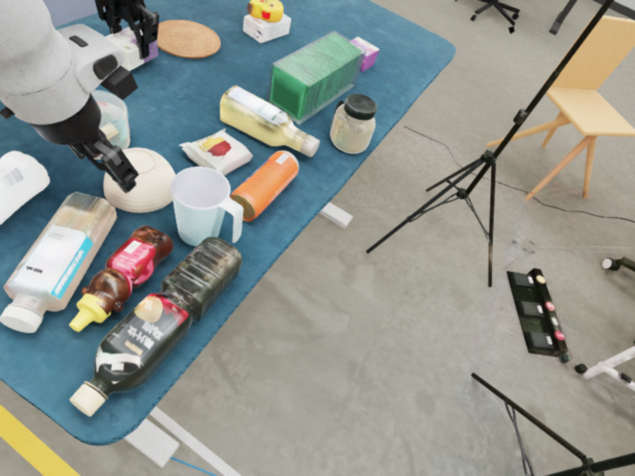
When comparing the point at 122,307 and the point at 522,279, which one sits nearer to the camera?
the point at 122,307

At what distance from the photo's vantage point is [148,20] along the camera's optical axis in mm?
781

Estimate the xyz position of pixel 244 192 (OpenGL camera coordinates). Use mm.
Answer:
(-117, 73, -673)

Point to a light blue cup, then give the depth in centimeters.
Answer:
[204,205], 67.2 centimeters

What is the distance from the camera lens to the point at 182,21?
1022 millimetres

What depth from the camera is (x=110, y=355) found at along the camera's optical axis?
1.544 ft

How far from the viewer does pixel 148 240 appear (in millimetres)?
586

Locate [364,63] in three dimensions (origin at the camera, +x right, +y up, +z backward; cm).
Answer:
(11.9, 44.6, -107.7)

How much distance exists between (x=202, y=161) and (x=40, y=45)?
0.354 m

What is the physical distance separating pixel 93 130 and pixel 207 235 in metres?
0.209

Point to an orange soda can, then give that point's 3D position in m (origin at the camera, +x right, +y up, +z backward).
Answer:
(279, 171), at (-0.065, 0.114, -0.724)

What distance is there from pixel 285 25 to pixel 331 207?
0.915 metres

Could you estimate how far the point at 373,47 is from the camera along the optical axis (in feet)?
3.591

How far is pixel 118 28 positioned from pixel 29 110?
0.520m

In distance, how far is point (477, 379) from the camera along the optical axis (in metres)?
1.536

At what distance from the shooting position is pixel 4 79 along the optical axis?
0.398 meters

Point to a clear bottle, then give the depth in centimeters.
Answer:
[83,235], 56.5 centimeters

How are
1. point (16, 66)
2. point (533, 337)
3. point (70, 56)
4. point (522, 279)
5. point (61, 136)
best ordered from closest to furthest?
point (16, 66), point (70, 56), point (61, 136), point (533, 337), point (522, 279)

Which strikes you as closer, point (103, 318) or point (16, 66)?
point (16, 66)

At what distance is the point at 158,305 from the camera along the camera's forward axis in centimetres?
51.7

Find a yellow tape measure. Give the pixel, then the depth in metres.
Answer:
(263,11), 1.030 metres
